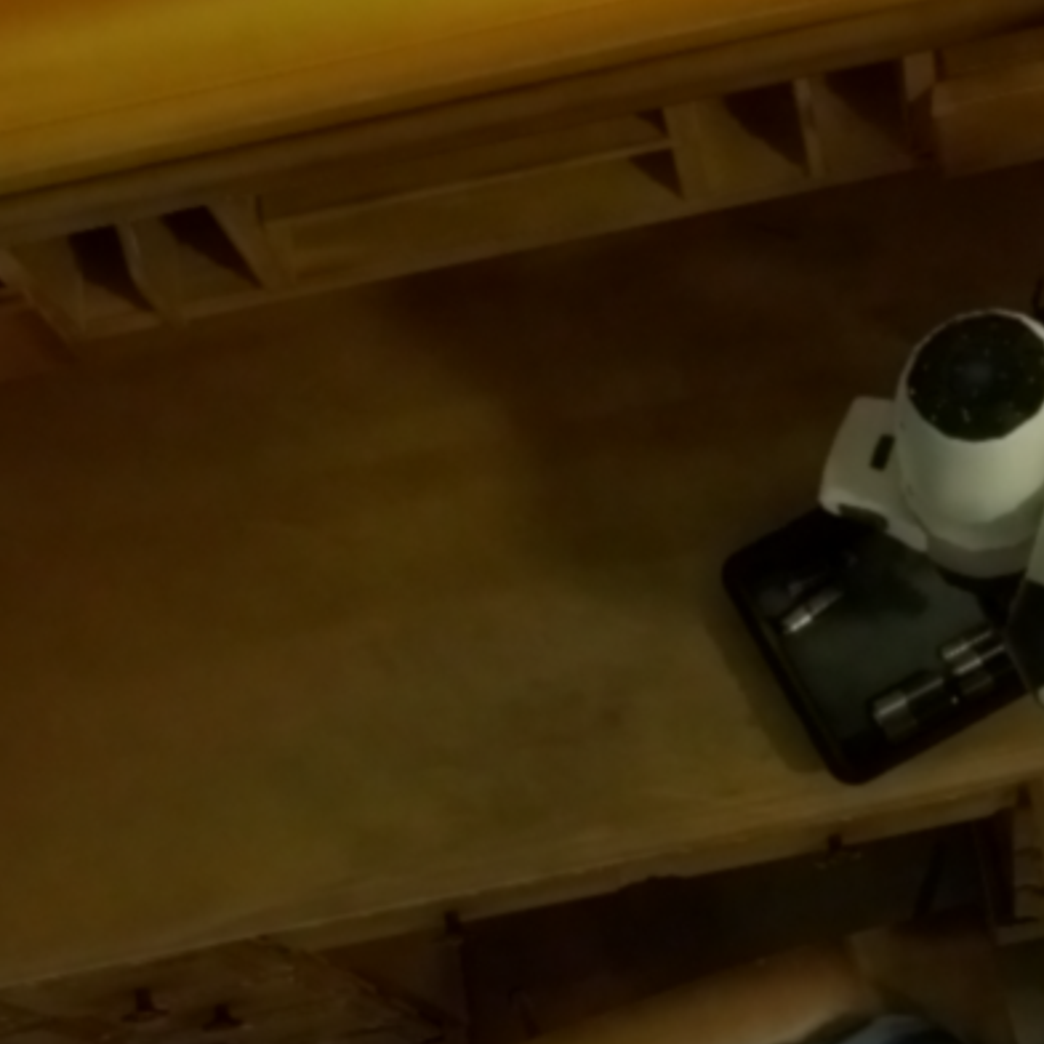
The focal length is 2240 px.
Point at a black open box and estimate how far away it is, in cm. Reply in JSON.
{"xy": [914, 616], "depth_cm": 147.7}
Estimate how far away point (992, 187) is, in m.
1.584
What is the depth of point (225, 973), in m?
1.562
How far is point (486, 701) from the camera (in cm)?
148.5
